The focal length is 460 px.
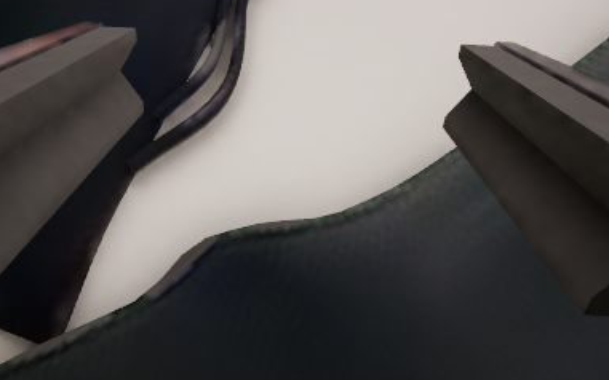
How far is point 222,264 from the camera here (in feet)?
0.526

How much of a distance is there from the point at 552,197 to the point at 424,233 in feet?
0.312

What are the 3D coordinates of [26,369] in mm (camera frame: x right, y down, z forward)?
(-92, 59, 150)

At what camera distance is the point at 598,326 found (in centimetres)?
15.6

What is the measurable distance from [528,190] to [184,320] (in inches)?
4.71

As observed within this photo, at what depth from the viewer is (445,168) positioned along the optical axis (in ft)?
0.579

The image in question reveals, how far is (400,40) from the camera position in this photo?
0.228m

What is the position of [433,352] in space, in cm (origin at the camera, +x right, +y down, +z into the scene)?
(4.0, 5.0, 14.7)

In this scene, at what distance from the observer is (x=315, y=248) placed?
0.511 ft

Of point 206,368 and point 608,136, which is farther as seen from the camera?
point 206,368

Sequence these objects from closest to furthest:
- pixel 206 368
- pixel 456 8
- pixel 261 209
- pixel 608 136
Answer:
pixel 608 136 → pixel 206 368 → pixel 261 209 → pixel 456 8

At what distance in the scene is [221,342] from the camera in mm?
152

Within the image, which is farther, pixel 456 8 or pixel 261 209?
pixel 456 8

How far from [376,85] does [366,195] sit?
5.6 centimetres

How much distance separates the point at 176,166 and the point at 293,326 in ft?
0.292

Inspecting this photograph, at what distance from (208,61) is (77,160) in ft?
0.475

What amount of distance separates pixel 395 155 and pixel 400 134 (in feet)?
0.035

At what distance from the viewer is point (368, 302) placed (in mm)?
151

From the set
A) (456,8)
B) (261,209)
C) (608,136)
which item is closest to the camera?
(608,136)

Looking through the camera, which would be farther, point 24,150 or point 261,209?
point 261,209

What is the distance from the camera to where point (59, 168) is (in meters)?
0.071

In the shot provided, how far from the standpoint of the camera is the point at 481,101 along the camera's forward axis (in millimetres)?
99

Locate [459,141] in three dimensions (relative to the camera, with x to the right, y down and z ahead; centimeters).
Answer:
(3.2, -1.0, 9.9)
